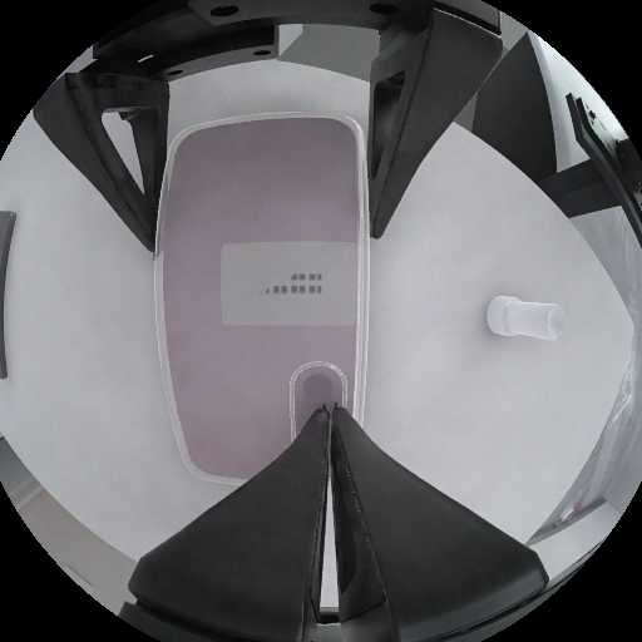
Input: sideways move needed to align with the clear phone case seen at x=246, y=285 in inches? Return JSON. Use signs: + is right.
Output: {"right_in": -1.1}
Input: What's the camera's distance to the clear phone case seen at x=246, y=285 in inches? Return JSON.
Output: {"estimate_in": 3.0}
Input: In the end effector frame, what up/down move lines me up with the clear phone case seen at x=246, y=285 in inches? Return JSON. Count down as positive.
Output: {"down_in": -1.9}
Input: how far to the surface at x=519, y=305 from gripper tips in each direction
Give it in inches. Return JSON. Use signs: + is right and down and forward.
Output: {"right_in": 3.4, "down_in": -1.6, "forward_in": 0.5}
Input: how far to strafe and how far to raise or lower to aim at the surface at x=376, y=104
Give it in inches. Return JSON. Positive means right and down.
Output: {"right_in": 0.7, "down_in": -4.6}
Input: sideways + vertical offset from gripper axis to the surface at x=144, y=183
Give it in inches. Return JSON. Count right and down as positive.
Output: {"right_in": -2.9, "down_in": -3.6}
